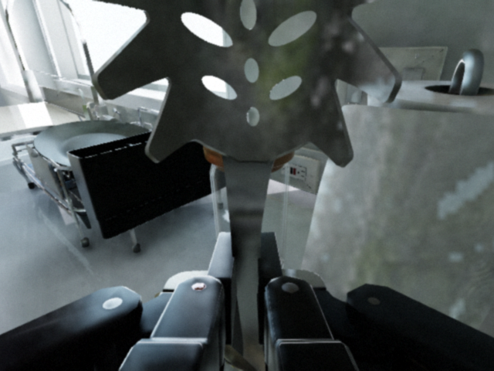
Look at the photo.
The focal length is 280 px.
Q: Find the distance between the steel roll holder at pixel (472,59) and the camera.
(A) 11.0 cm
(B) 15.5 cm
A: (B) 15.5 cm
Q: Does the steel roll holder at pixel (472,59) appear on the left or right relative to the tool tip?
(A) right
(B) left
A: (A) right
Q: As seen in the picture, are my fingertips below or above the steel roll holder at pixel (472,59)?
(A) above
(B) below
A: (B) below
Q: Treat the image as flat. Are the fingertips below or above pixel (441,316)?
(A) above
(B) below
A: (A) above
